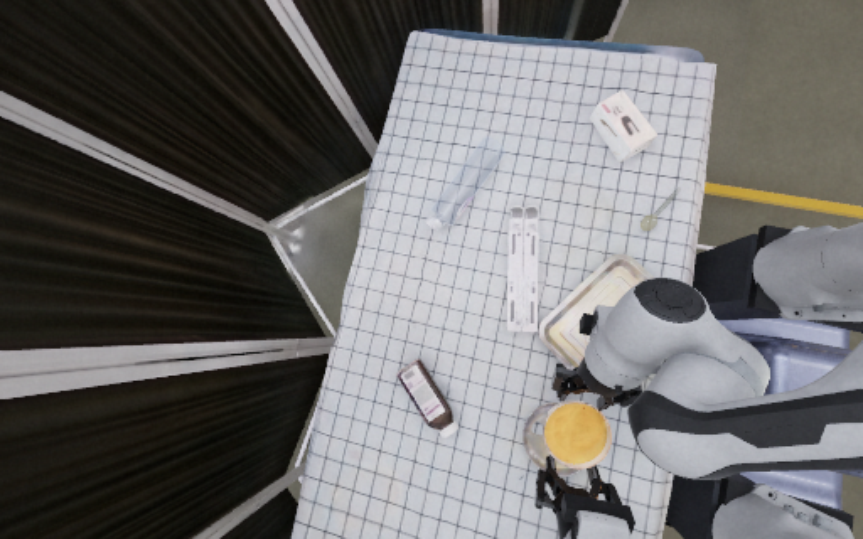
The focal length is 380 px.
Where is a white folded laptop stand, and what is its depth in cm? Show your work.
Position in the image: (521, 307)
Opposite edges: (523, 207), (523, 331)
Span in the image = 331 − 207 = 124 px
Actual span ≈ 27.3 cm
Depth = focal length × actual span ÷ span in the image = 380 × 27.3 ÷ 124 = 83.7 cm
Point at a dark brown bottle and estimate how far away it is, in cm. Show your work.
Position in the image: (417, 371)
Opposite edges: (408, 365), (446, 427)
Span in the image = √((446 − 408)² + (427 − 365)²) = 73 px
Actual span ≈ 14.5 cm
Depth = focal length × actual span ÷ span in the image = 380 × 14.5 ÷ 73 = 75.5 cm
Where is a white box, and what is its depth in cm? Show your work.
Position in the image: (634, 133)
Opposite edges: (605, 100), (640, 151)
Span in the image = √((640 − 605)² + (151 − 100)²) = 62 px
Actual span ≈ 13.1 cm
Depth = focal length × actual span ÷ span in the image = 380 × 13.1 ÷ 62 = 80.3 cm
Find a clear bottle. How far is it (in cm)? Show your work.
Position in the image: (482, 170)
Opposite edges: (437, 223), (497, 141)
Span in the image = √((497 − 437)² + (223 − 141)²) = 102 px
Actual span ≈ 22.1 cm
Depth = focal length × actual span ÷ span in the image = 380 × 22.1 ÷ 102 = 82.3 cm
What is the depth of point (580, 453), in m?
0.696
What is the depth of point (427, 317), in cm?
86.1
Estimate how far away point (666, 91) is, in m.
0.861
